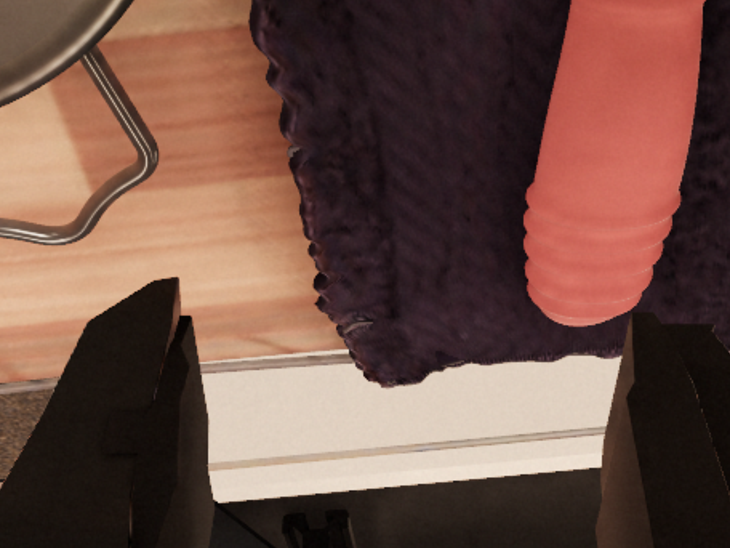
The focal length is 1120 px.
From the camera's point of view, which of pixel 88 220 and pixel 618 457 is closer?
pixel 618 457

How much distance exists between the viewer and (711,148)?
17.3 cm

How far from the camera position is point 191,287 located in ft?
0.682

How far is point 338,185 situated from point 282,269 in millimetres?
36

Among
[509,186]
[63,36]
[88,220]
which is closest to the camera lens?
[63,36]

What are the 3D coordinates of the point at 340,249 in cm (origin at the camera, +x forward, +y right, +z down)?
(18.3, -0.4, -0.4)

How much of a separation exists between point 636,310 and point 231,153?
76mm

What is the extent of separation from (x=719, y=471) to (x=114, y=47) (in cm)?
11.1

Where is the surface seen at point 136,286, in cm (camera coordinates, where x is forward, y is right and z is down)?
(20.7, -4.2, 0.2)

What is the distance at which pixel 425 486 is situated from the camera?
335 millimetres

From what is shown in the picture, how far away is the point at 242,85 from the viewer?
175mm

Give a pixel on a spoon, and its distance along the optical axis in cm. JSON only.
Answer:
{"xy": [594, 112], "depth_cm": 15.5}

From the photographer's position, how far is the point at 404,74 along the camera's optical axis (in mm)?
163

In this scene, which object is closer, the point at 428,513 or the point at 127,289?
the point at 127,289

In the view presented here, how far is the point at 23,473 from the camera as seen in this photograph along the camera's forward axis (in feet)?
0.336

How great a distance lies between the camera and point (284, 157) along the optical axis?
18.6 cm

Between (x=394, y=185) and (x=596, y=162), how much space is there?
0.033m

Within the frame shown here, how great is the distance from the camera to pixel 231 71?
0.173 meters
